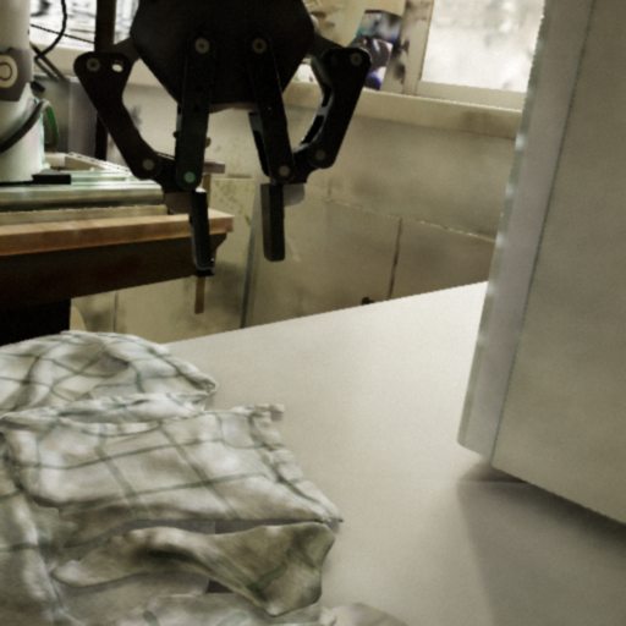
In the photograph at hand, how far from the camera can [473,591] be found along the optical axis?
1.007ft

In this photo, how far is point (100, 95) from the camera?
0.325 metres

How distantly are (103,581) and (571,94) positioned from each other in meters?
0.283

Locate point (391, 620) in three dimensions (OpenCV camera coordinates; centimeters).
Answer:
(2.9, 11.4, 27.5)

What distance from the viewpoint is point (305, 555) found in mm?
303

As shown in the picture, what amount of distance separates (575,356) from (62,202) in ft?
2.190

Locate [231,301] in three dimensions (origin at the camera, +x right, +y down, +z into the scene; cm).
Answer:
(-23.8, -3.4, 217.6)

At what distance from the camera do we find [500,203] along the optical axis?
1636mm

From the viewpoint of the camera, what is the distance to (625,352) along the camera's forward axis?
33.6cm

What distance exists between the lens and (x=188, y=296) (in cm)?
205.0

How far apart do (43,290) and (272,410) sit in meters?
0.487

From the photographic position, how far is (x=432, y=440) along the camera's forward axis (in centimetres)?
44.1

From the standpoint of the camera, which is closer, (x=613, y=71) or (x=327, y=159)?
(x=613, y=71)

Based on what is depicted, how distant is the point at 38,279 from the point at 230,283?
4.363 ft

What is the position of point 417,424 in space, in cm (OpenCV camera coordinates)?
(6.5, 6.9, 46.1)

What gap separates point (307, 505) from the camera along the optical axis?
0.343 metres

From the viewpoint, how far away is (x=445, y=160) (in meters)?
1.717

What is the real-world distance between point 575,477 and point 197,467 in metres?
0.181

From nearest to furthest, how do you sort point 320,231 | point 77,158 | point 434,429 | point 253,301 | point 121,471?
1. point 121,471
2. point 434,429
3. point 77,158
4. point 320,231
5. point 253,301

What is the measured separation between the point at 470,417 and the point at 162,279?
65.1 cm

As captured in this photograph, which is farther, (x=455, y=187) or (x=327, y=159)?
(x=455, y=187)

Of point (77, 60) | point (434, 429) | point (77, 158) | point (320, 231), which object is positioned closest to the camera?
point (77, 60)

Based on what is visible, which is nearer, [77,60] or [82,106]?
[77,60]
